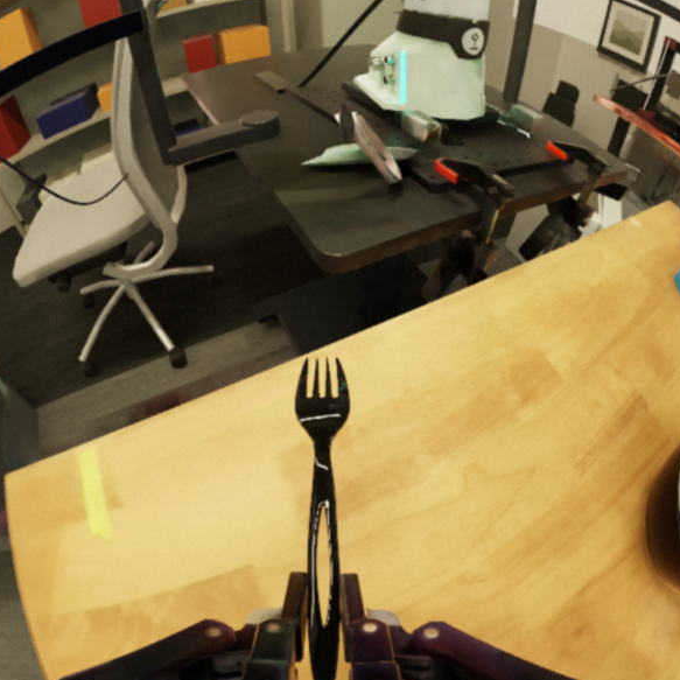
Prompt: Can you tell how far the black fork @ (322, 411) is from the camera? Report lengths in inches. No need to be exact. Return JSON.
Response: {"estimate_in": 7}

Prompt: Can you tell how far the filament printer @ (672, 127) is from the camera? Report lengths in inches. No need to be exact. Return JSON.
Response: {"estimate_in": 32}

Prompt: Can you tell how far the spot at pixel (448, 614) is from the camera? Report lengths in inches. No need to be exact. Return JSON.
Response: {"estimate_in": 8}

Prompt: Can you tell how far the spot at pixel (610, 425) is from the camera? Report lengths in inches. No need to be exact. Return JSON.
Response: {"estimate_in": 11}

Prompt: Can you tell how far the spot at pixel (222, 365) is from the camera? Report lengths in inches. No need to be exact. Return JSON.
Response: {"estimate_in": 46}

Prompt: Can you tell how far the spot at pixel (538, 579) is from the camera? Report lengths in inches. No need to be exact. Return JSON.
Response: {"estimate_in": 8}

